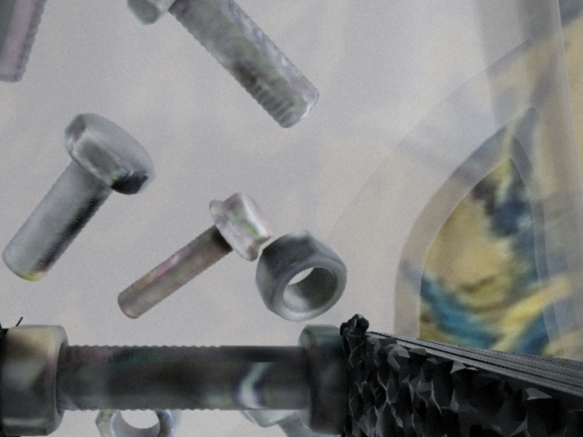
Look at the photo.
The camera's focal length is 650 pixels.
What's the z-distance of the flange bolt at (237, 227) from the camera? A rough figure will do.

Around 12 cm

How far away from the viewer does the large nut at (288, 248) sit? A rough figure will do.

Around 12 cm

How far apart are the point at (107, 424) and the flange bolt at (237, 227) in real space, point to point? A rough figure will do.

Around 5 cm

